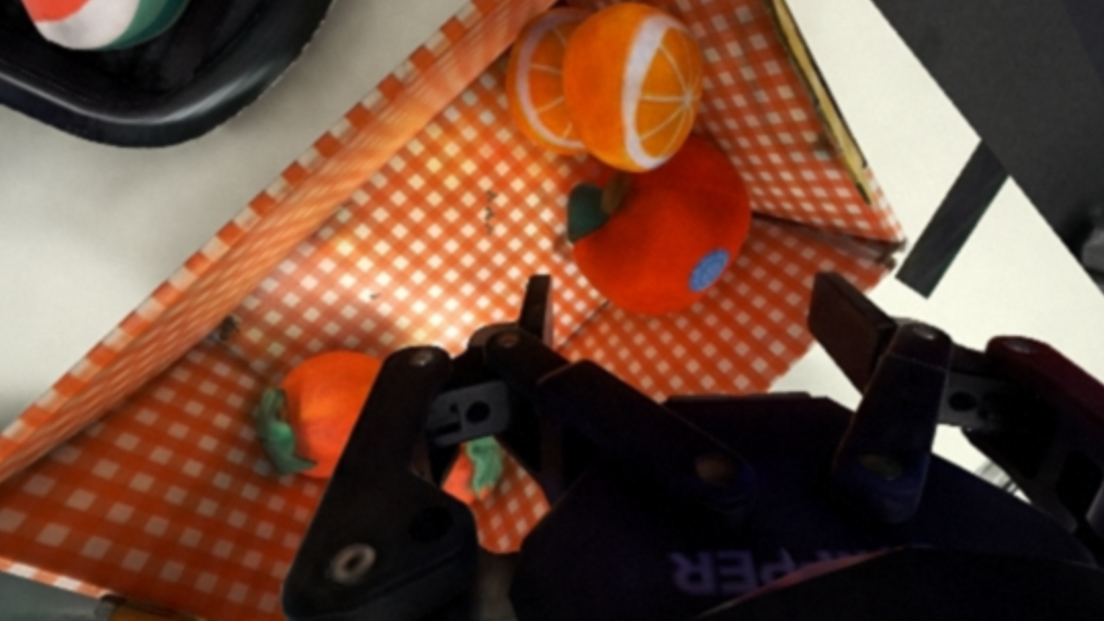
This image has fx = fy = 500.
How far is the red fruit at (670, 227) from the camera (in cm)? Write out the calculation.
True size ≈ 7.7 cm
Edge pixels: (577, 266), (749, 196)
Apparent size = √((749 − 577)² + (266 − 196)²) = 186 px
Distance from the camera = focal length × true size / apparent size = 500 × 7.7 / 186 = 20.7 cm
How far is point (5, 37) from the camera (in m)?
0.157
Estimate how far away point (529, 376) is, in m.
0.101
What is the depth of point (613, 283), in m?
0.200
